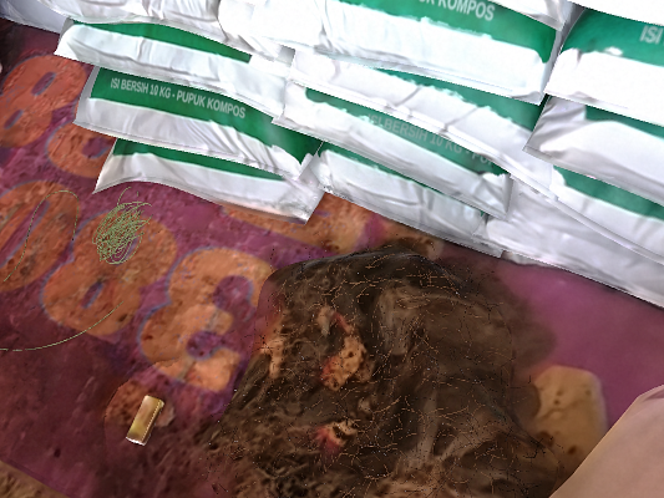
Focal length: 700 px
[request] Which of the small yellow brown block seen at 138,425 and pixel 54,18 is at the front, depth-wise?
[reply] The small yellow brown block seen at 138,425
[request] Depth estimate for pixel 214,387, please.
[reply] 0.824m
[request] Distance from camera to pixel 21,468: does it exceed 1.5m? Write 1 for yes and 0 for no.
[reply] 0
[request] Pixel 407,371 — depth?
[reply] 0.757m
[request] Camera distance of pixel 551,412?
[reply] 0.747m
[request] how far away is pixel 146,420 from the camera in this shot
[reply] 0.802m
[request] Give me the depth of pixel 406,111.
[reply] 0.720m
